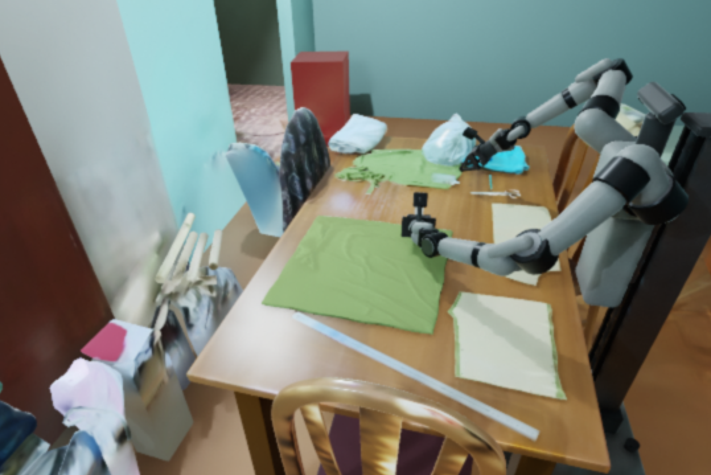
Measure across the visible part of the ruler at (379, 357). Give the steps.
True span ≈ 62.7 cm
Opposite edges: (293, 314), (537, 436)
Span in the image = √((537 − 293)² + (436 − 314)²) = 273 px
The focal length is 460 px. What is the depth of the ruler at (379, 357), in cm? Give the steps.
Depth = focal length × true span ÷ span in the image = 460 × 62.7 ÷ 273 = 105.6 cm
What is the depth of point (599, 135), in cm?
119.3
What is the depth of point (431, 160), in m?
1.944
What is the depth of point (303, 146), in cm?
178.2
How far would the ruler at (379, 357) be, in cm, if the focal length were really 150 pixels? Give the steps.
Depth = focal length × true span ÷ span in the image = 150 × 62.7 ÷ 273 = 34.5 cm
